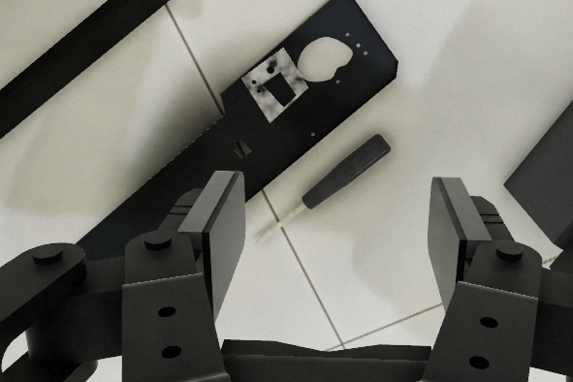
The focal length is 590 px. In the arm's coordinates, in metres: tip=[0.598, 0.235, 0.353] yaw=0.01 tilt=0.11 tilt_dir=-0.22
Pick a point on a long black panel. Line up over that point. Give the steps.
Long black panel: at (274, 106)
Spot straight below the gripper: (301, 27)
Gap right in the picture ~ -0.021 m
Gap up in the picture ~ -0.060 m
Picture right, in the arm's axes = (cos(yaw), sin(yaw)) = (cos(0.01), sin(0.01)) = (1.000, 0.010)
Picture up, in the arm's axes = (-sin(yaw), cos(yaw)) = (-0.010, 1.000)
Move = gap right * picture right + gap up * picture up = -0.021 * (1.000, 0.010) + (-0.060) * (-0.010, 1.000) = (-0.020, -0.060) m
Target = tip + move = (0.598, 0.235) + (-0.020, -0.060) = (0.578, 0.175) m
Length of the move = sqrt((-0.020)**2 + (-0.060)**2) = 0.063 m
Lined up to begin with (within 0.02 m)? 0.063 >= 0.02, so no
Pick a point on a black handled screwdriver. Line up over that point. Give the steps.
Black handled screwdriver: at (326, 191)
Spot straight below the gripper: (301, 27)
Gap right in the picture ~ 0.019 m
Gap up in the picture ~ -0.125 m
Picture right, in the arm's axes = (cos(yaw), sin(yaw)) = (cos(0.01), sin(0.01)) = (1.000, 0.010)
Picture up, in the arm's axes = (-sin(yaw), cos(yaw)) = (-0.010, 1.000)
Move = gap right * picture right + gap up * picture up = 0.019 * (1.000, 0.010) + (-0.125) * (-0.010, 1.000) = (0.020, -0.125) m
Target = tip + move = (0.598, 0.235) + (0.020, -0.125) = (0.618, 0.110) m
Length of the move = sqrt(0.020**2 + (-0.125)**2) = 0.127 m
Lined up to begin with (within 0.02 m)? 0.127 >= 0.02, so no
